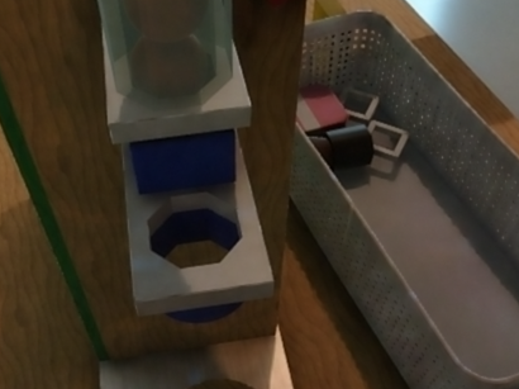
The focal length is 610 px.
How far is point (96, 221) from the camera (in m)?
0.23
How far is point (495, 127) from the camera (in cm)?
41.4
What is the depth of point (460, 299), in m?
0.33
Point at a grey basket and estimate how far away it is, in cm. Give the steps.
Pixel: (460, 335)
Edges: (333, 268), (514, 152)
Apparent size = sqrt((514 - 333)**2 + (268 - 152)**2) = 215 px
True size ~ 11.1 cm
Depth = focal length * true size / apparent size = 610 * 11.1 / 215 = 31.5 cm
